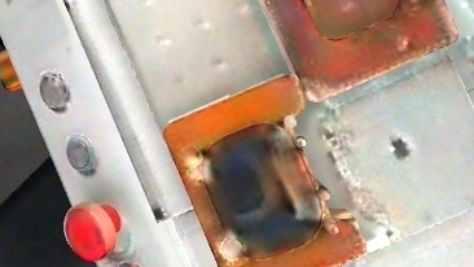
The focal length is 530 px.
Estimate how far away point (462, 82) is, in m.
0.249
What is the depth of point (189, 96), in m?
0.242
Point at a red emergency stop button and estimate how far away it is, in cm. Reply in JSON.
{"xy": [97, 232], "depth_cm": 28.2}
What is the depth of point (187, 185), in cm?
22.2
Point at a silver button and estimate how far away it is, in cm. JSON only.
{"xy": [77, 143], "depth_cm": 30.3}
